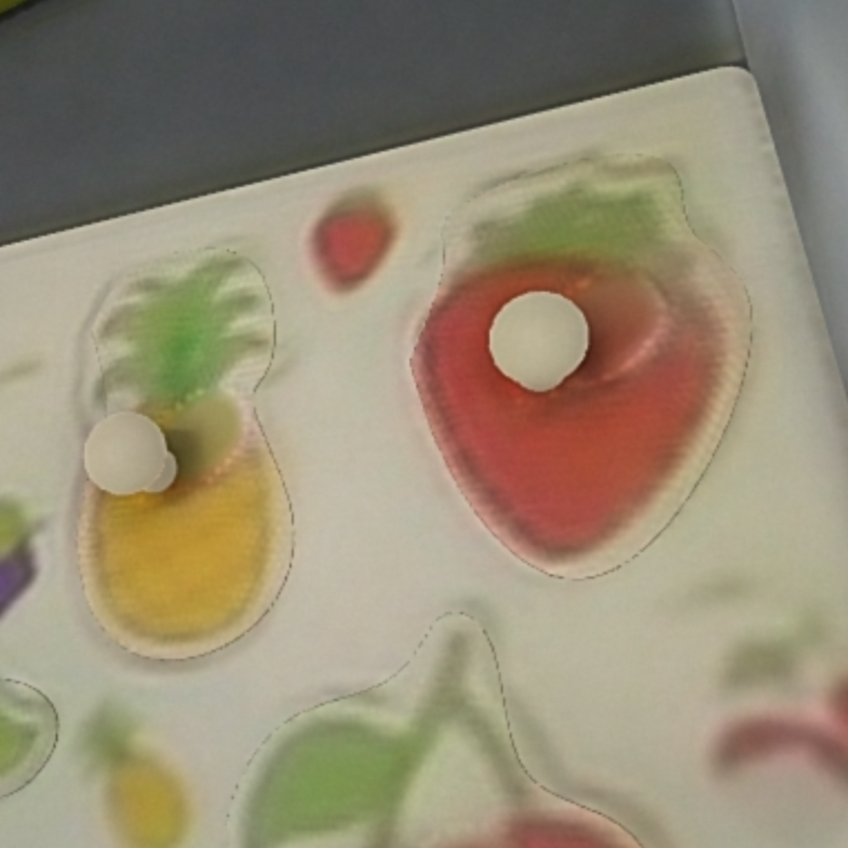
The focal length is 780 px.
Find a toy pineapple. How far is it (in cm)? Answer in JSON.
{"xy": [188, 568], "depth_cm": 11.7}
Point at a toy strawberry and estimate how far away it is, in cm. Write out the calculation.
Location: (597, 357)
Edges: (435, 438), (743, 284)
Size in the image = √((743 - 435)² + (438 - 284)²) = 344 px
Real size ≈ 4.6 cm
Distance from the camera = focal length · real size / size in the image = 780 · 4.6 / 344 = 10.4 cm
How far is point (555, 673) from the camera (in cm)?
9.8
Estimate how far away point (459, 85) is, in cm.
13.6
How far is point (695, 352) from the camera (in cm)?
10.4
